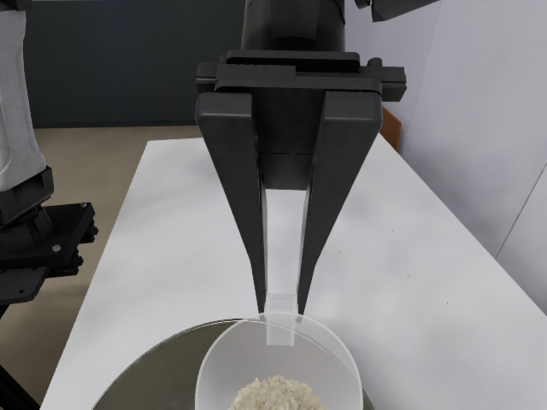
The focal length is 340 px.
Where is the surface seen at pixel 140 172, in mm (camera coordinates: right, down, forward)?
(-276, -67, 699)

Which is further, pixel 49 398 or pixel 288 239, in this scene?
pixel 288 239

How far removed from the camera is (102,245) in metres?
1.615

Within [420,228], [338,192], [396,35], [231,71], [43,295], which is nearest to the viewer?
[231,71]

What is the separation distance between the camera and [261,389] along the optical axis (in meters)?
0.186

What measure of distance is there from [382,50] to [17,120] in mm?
953

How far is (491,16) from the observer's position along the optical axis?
55.7cm

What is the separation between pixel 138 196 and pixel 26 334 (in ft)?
3.329

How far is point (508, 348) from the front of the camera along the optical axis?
0.380 metres

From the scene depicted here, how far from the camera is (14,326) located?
125.9 centimetres

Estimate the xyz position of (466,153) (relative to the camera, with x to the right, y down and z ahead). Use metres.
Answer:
(0.369, -0.099, 0.642)

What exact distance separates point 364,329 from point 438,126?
52.4 centimetres

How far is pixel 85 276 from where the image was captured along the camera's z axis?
1.458m

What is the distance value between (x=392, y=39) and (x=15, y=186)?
934mm

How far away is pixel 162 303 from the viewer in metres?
0.432

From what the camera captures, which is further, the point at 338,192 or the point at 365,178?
the point at 365,178

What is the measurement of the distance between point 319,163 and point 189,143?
0.721 m

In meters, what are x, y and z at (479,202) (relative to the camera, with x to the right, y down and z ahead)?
(0.376, -0.004, 0.612)

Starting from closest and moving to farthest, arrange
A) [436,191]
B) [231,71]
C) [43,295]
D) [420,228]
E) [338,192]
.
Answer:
[231,71] < [338,192] < [420,228] < [436,191] < [43,295]

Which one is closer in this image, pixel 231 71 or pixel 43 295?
pixel 231 71

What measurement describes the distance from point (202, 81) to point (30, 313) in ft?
5.138

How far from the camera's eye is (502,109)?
0.546 meters

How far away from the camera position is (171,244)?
52.1cm
